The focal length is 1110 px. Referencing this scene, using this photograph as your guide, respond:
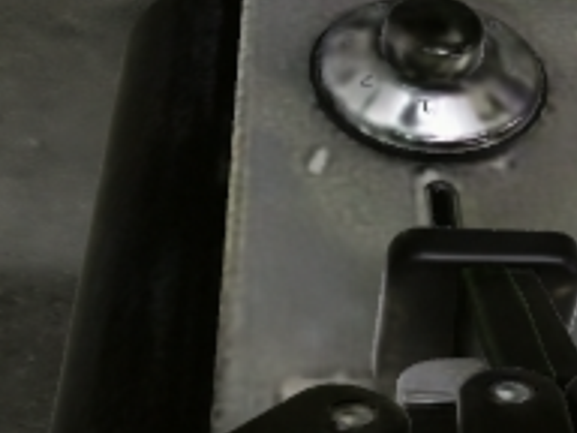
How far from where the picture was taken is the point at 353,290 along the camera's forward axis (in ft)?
0.653

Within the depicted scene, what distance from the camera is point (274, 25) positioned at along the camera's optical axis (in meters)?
0.248

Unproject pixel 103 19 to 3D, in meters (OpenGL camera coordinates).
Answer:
(-0.048, 0.051, -0.287)

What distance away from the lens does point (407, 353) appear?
0.181m

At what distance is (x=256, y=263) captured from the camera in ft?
0.663

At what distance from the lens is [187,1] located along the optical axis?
25.8cm

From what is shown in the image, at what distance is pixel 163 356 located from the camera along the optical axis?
19.0 centimetres

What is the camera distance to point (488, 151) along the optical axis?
22.2 centimetres

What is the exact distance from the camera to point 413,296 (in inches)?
6.74

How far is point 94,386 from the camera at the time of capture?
19.3cm

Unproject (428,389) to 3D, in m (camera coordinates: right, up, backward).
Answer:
(0.017, -0.021, -0.136)
